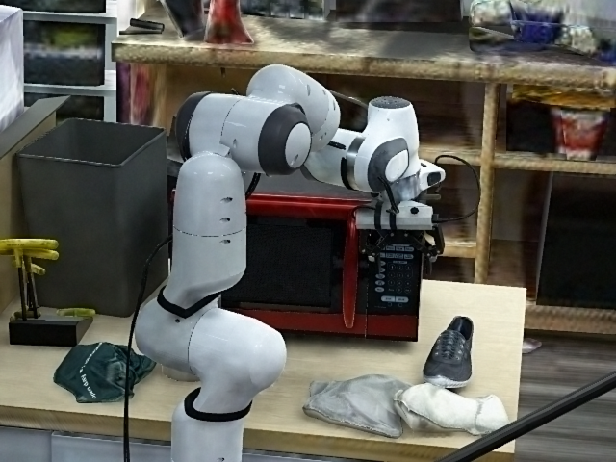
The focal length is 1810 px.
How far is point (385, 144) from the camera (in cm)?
303.7
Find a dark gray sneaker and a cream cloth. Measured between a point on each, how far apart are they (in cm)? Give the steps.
Dark gray sneaker: at (456, 363), depth ≈ 329.5 cm
Cream cloth: at (432, 411), depth ≈ 309.0 cm
Offset in the image plane ≈ 8.9 cm
Depth offset = 329.5 - 309.0 = 20.5 cm
Distance = √(offset in the image plane² + depth offset²) = √(8.9² + 20.5²) = 22.3 cm
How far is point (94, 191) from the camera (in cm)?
350.5
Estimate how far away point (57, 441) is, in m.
3.16
